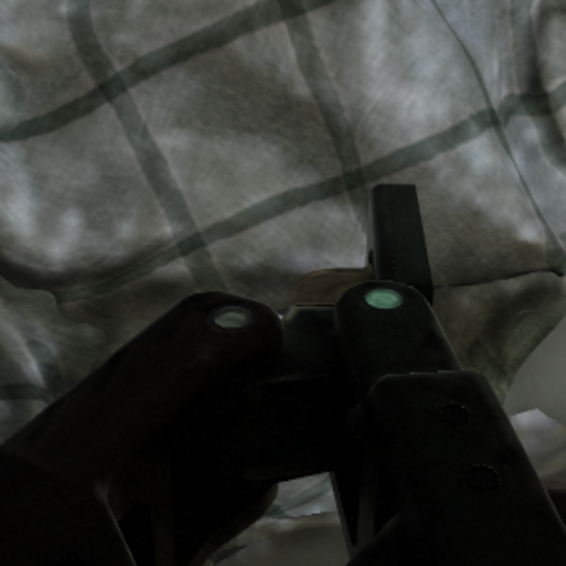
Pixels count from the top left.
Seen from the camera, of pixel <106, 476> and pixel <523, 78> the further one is pixel <523, 78>.
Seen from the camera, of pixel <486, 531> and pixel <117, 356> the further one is pixel <117, 356>.
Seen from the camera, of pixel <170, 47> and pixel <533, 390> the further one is pixel <533, 390>.
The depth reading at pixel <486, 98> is 20cm.
